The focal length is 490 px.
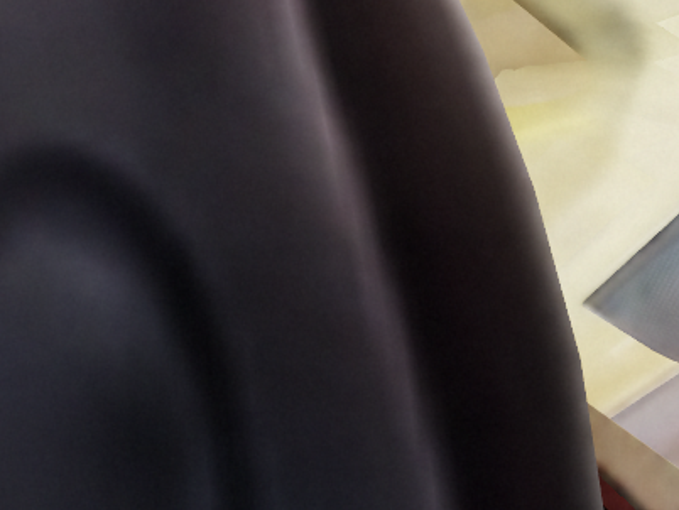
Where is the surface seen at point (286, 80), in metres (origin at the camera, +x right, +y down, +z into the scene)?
(-0.004, -0.011, 0.034)

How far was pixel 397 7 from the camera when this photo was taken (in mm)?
40

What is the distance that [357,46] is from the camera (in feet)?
0.119

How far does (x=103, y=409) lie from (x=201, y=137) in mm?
17

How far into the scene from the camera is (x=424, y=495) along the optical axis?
0.026 meters

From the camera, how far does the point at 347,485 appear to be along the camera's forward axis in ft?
0.082

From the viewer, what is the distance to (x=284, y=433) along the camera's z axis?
25mm

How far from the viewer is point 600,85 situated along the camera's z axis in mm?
258

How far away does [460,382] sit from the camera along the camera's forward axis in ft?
0.093

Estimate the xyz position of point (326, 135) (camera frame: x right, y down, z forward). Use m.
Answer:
(-0.001, -0.007, 0.032)

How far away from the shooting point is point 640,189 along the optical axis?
24.7 cm

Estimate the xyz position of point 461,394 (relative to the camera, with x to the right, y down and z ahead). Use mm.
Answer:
(6, 8, 28)

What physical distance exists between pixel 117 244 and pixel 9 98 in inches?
0.53

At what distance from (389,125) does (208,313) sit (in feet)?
0.054

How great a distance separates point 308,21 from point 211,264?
0.019 m

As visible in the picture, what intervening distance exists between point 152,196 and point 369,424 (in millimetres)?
18

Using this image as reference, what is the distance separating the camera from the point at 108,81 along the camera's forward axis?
0.104ft
